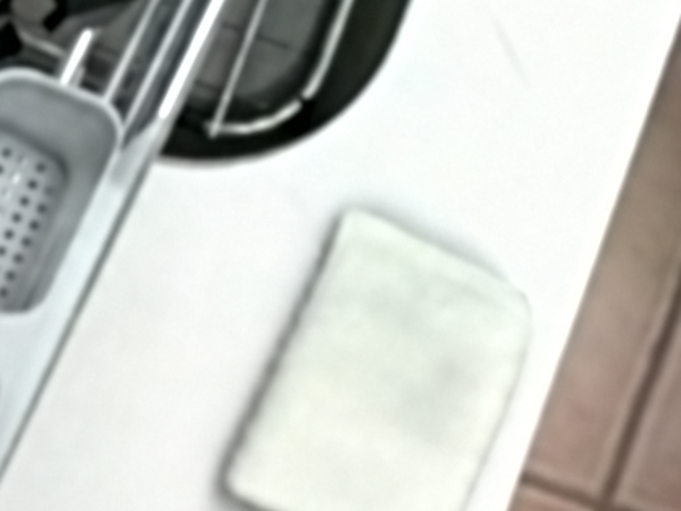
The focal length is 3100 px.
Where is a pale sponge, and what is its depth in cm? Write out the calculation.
Location: (406, 377)
Edges: (282, 345), (492, 442)
Apparent span = √((492 - 282)² + (442 - 345)²) = 231 px
Physical span ≈ 7.7 cm
Distance = focal length × physical span / apparent span = 3100 × 7.7 / 231 = 103.3 cm
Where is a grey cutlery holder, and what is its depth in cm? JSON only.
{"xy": [18, 109], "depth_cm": 99.9}
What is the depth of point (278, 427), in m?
1.014
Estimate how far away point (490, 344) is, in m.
1.029
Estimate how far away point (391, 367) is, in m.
1.025
